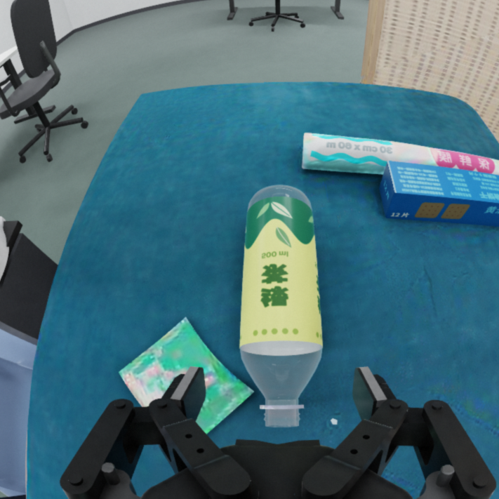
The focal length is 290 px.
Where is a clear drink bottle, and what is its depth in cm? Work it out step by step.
Pixel: (292, 264)
Edges: (241, 305), (320, 305)
Size in the image = 320 − 241 = 79 px
Physical size ≈ 6.3 cm
Distance from the camera = focal length × physical size / size in the image = 290 × 6.3 / 79 = 23.1 cm
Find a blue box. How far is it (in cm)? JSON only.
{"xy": [454, 190], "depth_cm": 29.7}
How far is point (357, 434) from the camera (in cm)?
8.3
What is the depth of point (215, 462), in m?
0.067
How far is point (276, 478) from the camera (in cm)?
6.9
